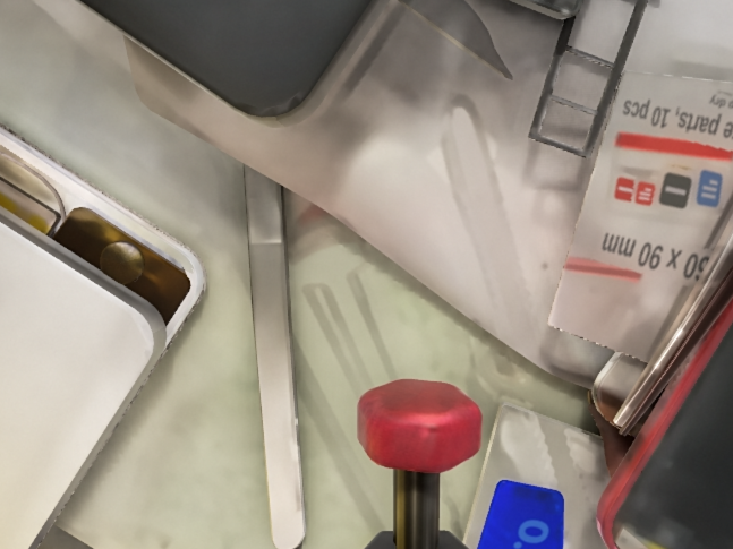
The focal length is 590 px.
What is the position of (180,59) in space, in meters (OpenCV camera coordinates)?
(-0.035, -0.041, 0.114)

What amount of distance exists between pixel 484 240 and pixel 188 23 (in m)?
0.080

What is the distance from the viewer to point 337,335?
155mm

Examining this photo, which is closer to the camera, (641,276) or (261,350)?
(641,276)

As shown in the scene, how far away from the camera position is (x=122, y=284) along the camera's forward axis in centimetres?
14.9

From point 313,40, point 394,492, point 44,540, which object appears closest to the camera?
point 394,492

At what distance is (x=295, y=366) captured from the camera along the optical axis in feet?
0.515

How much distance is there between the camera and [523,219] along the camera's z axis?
0.457ft

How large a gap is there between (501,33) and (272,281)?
0.080 meters

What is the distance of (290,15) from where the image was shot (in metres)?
0.111

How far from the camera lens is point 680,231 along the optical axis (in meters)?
0.127

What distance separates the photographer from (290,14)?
0.111 metres

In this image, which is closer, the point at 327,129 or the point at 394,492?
the point at 394,492

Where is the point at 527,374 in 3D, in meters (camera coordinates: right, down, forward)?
(0.043, 0.026, 0.154)

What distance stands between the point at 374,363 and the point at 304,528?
0.048m

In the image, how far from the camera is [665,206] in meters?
0.126

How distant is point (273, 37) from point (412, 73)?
0.036m
